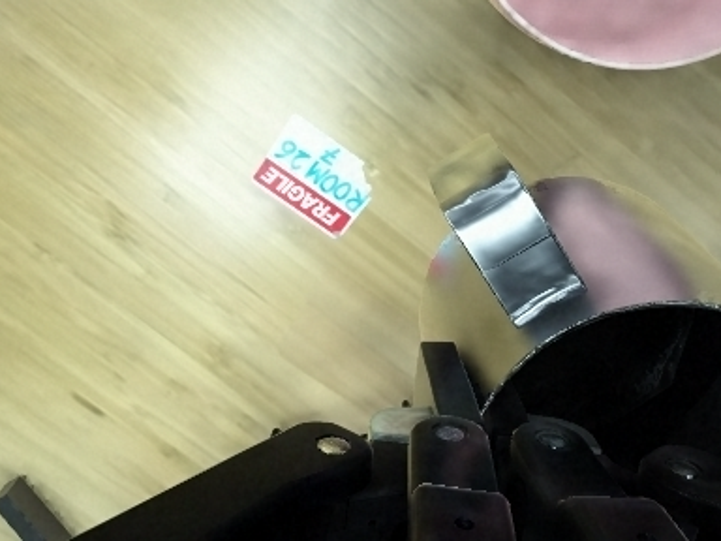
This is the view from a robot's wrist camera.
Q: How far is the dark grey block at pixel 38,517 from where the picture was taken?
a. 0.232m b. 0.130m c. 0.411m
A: c
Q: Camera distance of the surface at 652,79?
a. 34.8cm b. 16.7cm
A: a
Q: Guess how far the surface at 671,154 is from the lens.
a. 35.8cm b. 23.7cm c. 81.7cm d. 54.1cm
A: a
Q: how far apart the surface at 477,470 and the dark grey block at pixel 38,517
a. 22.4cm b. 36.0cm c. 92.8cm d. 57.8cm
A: b
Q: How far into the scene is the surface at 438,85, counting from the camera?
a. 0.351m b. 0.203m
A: a
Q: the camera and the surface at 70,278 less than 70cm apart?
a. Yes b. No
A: a
